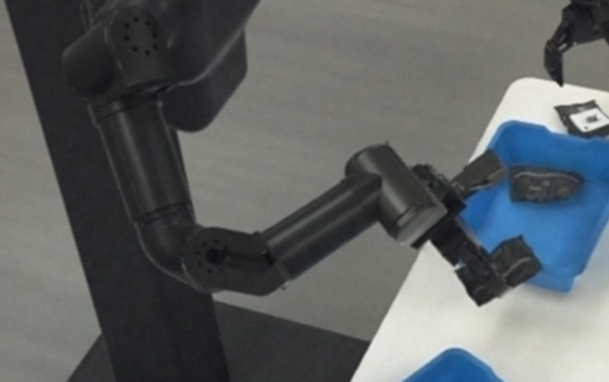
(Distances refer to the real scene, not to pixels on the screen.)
Between the spot at pixel column 106, row 292 and the spot at pixel column 605, row 126, the distance is 0.9 meters.
The scene depth at the black packet at column 586, row 126 is 2.7 meters.
Measured from the camera, the spot at pixel column 563, row 29 is 2.6 meters away.
